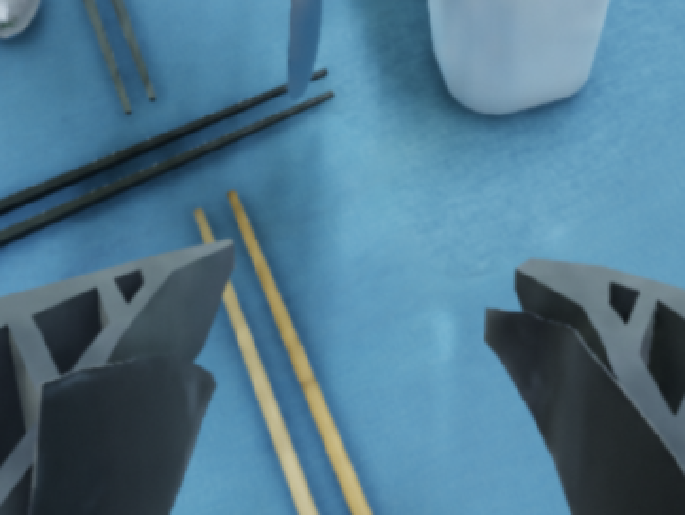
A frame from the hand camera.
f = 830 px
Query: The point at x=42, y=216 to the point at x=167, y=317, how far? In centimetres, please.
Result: 30.8 cm
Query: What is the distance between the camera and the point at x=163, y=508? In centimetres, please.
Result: 9.7 cm
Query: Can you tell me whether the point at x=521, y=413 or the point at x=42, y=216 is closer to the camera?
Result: the point at x=521, y=413
